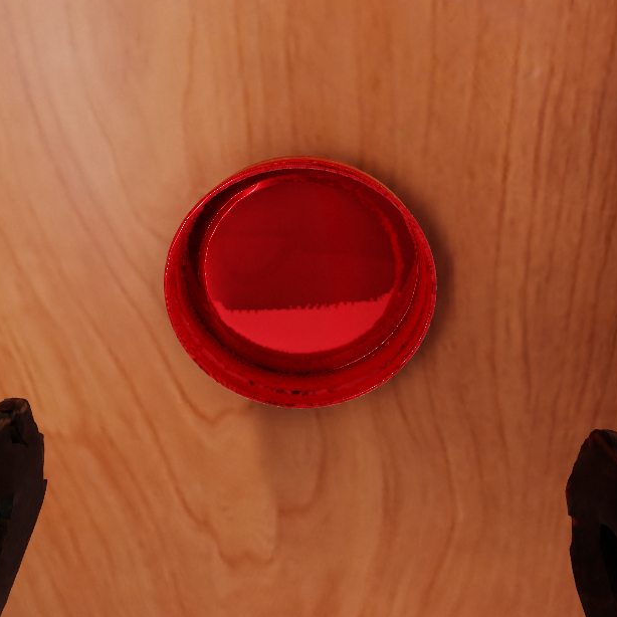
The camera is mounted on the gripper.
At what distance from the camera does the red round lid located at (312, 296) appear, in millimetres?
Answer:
Roughly 151 mm
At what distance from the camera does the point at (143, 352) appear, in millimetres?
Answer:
Roughly 160 mm
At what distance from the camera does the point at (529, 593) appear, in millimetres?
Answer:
Roughly 203 mm
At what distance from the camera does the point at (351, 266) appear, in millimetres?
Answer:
Roughly 147 mm
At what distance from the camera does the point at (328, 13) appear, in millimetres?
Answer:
Roughly 121 mm
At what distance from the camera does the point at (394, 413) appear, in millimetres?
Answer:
Roughly 169 mm
